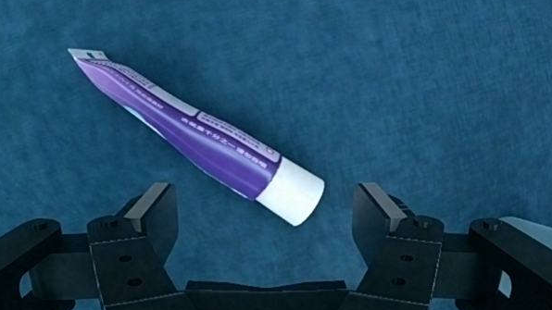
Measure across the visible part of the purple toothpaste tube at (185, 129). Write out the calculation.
True size ≈ 12.6 cm
Endpoints: (79, 66), (271, 180)
Size in pixels = √((271 - 79)² + (180 - 66)²) = 223 px
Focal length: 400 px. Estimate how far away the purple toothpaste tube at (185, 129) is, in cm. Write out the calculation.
Distance from the camera = focal length · true size / size in pixels = 400 · 12.6 / 223 = 22.6 cm
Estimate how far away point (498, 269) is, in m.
0.083
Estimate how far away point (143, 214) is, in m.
0.104
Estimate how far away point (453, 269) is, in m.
0.086
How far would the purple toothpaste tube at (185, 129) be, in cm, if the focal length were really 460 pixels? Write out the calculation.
Distance from the camera = focal length · true size / size in pixels = 460 · 12.6 / 223 = 26.0 cm
